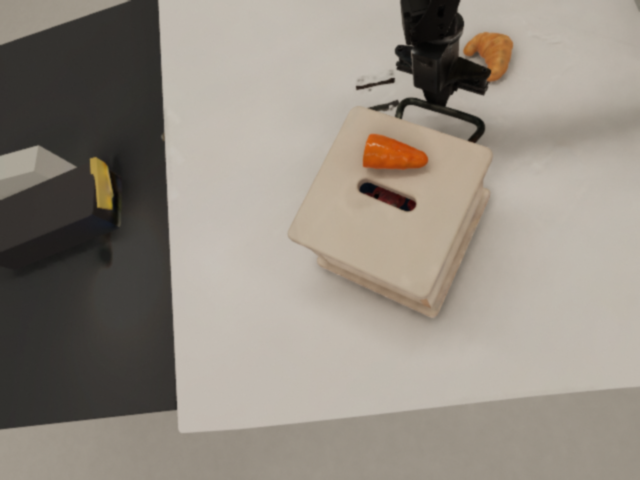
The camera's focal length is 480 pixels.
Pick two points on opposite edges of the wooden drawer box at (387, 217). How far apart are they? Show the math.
Real size ≈ 21.8 cm
Endpoints: (357, 283), (440, 105)
Apparent size = sqrt((440 - 357)^2 + (283 - 105)^2) = 196 px
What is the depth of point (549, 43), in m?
0.58
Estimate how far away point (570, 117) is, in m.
0.55
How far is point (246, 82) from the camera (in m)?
0.69
